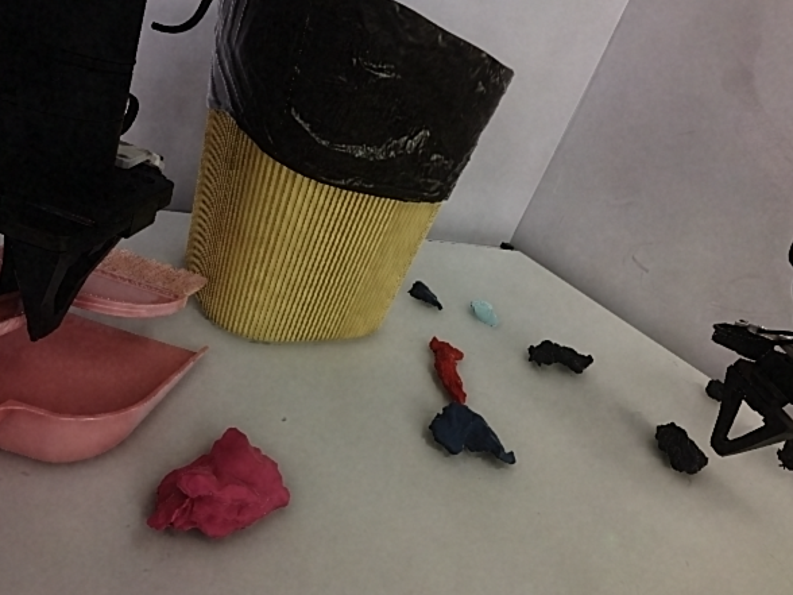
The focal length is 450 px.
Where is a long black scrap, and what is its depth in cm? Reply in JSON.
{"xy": [554, 355], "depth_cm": 59.3}
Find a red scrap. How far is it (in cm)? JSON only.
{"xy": [453, 382], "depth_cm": 44.4}
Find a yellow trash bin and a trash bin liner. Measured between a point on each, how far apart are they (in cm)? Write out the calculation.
Yellow trash bin: pixel (263, 221), depth ≈ 36.2 cm
Trash bin liner: pixel (413, 118), depth ≈ 35.4 cm
Offset in the image plane ≈ 14.6 cm
Depth offset = 36.2 - 35.4 = 0.8 cm
Total distance = √(offset in the image plane² + depth offset²) = √(14.6² + 0.8²) = 14.6 cm
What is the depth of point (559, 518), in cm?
35.2
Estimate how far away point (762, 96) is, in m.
0.793
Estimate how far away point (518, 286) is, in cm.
84.4
